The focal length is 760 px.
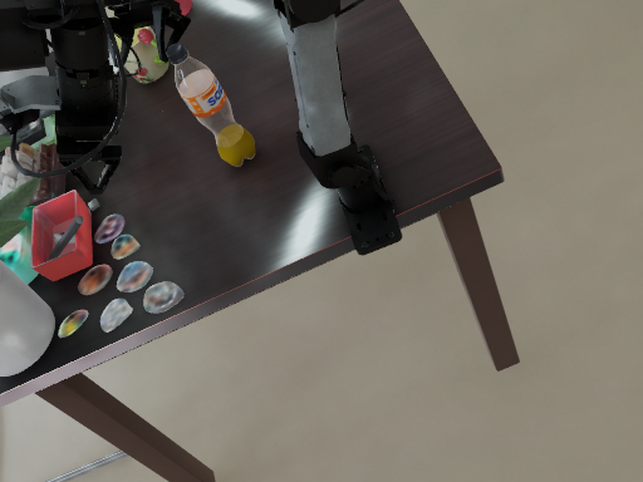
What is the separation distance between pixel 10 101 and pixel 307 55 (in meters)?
0.336

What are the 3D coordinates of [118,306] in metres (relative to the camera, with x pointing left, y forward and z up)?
(0.322, 1.203, -0.105)

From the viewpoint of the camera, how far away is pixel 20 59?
2.516 feet

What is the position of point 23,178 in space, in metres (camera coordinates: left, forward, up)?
(0.539, 1.380, 0.112)

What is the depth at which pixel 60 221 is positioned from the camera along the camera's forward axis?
1.369 metres

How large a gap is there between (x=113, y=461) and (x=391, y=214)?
1117 millimetres

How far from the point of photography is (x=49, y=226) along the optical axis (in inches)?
53.67

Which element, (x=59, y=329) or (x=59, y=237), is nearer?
(x=59, y=329)

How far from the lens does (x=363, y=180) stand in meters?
1.059

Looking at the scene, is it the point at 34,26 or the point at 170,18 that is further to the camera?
the point at 170,18

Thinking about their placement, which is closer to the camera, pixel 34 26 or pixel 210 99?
pixel 34 26

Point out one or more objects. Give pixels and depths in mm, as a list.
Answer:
- clear soda bottle (216, 116): 1204 mm
- potted plant (4, 321): 1114 mm

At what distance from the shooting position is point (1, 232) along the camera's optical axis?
1.002 metres

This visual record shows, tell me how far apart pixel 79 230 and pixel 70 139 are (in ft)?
1.530

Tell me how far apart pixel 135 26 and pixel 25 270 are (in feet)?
1.481

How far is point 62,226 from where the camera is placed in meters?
1.365

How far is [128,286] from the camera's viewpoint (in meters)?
1.222

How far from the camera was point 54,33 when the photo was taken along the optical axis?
779 mm
